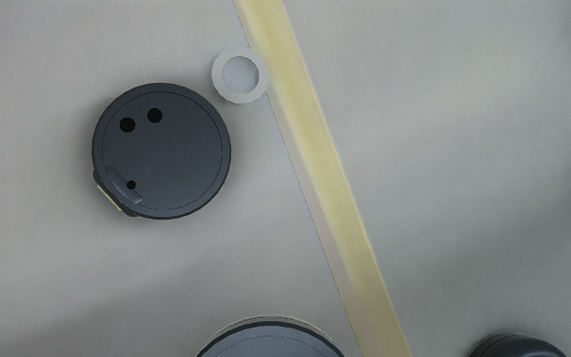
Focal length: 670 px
1. What distance separates the light grey ring at column 239, row 99 from the camera?
0.159 m
2. The spot at column 78, row 244 or the spot at column 516, row 108, which one's closer?
The spot at column 78, row 244
3. How far away does the spot at column 452, row 286 sit from the point where this was shot?
0.172 m
4. Tell me how far into the scene the spot at column 159, row 305 sits, measured from the camera.
0.153 m
5. depth of the spot at column 343, row 153
0.167 m
6. The spot at column 343, row 153 to the light grey ring at column 239, row 99, how far?
0.030 m
7. Camera-to-spot at column 464, row 325 range?
0.172 m
